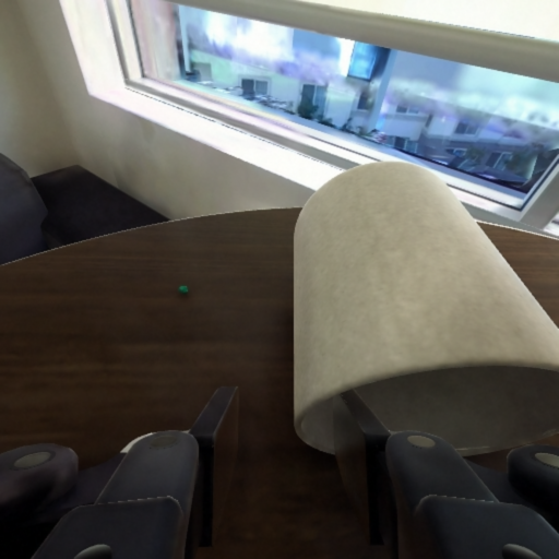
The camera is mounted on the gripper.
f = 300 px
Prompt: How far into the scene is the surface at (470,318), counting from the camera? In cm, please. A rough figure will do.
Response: around 7 cm

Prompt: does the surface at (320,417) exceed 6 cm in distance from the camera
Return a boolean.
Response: true

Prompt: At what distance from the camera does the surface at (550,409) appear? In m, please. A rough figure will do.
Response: around 0.09 m

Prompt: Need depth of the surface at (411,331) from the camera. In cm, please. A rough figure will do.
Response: around 7 cm

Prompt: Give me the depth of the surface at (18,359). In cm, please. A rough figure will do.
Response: around 13 cm

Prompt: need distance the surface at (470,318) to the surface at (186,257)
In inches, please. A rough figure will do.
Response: around 6 in

